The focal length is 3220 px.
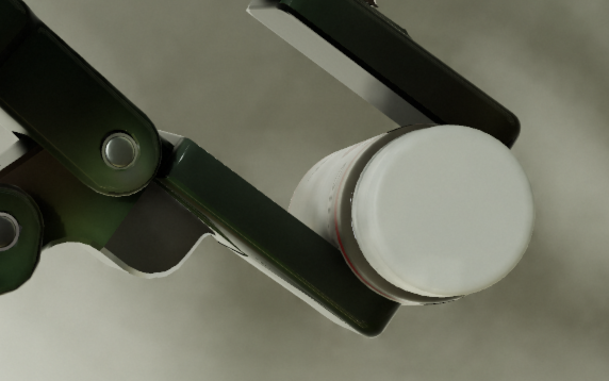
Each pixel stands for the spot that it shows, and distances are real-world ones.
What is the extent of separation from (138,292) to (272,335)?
25 millimetres

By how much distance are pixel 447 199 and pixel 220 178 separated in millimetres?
34

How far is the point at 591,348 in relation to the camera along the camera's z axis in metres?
0.57

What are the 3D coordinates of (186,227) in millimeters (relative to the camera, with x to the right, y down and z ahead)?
(-16, 5, 427)

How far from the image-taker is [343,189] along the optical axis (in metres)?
0.42

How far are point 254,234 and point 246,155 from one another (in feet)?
0.51

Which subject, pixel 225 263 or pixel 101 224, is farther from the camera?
pixel 225 263

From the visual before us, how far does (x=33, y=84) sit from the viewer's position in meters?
0.41

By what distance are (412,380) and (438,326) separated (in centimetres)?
1.1

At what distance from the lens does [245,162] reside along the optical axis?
58.1 centimetres

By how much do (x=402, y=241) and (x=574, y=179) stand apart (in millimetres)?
174

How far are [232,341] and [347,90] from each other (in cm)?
5.0

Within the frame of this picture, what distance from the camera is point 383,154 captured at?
0.41m

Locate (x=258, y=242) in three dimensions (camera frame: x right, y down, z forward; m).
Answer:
(-0.006, 0.007, 0.427)

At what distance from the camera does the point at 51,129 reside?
41.6 centimetres

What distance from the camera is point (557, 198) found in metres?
0.58

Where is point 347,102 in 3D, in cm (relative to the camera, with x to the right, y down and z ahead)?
(0.8, -1.6, 58.1)

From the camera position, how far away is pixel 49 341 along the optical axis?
22.84 inches

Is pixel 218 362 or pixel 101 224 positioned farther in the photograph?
pixel 218 362

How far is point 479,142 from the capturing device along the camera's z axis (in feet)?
1.34
